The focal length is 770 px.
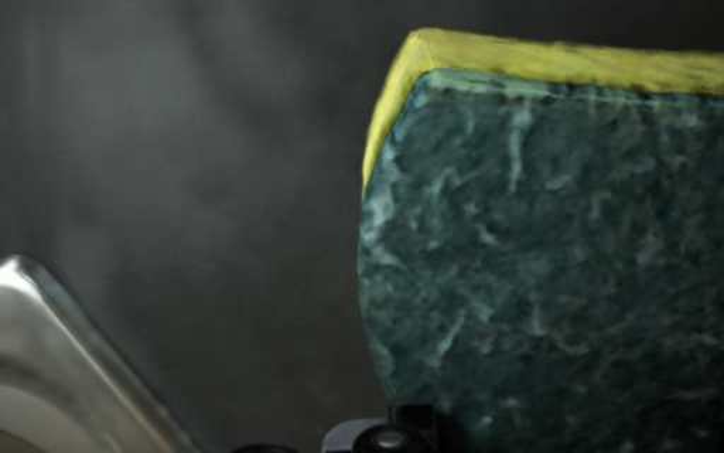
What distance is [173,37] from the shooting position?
0.202 meters

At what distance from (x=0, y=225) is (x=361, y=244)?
0.483 feet

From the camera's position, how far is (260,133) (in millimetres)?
211

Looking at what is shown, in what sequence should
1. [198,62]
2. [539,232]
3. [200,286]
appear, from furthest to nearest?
[200,286] → [198,62] → [539,232]

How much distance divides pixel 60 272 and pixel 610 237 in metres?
0.169

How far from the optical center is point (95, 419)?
243 mm

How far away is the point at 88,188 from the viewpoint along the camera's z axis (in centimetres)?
21.9

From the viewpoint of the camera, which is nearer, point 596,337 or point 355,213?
point 596,337

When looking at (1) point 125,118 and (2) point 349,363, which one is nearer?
(1) point 125,118

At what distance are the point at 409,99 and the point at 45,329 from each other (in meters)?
0.162

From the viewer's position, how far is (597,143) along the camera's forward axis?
11.3 centimetres

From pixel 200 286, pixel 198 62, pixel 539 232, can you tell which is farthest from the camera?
pixel 200 286

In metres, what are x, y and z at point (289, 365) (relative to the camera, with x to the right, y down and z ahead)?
(-0.023, 0.043, 0.240)

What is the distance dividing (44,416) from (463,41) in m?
0.192

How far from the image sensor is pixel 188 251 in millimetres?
226

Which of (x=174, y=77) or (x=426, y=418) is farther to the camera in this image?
(x=174, y=77)

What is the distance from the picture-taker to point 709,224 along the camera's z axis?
120mm

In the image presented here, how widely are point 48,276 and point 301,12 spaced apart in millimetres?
108

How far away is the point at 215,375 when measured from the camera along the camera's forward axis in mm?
242

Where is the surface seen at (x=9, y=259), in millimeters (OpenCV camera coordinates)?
(-103, 10, 226)

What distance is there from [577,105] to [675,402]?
61mm

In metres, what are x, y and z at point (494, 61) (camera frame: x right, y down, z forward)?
(0.021, -0.026, 0.121)

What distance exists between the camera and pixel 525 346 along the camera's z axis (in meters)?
0.130
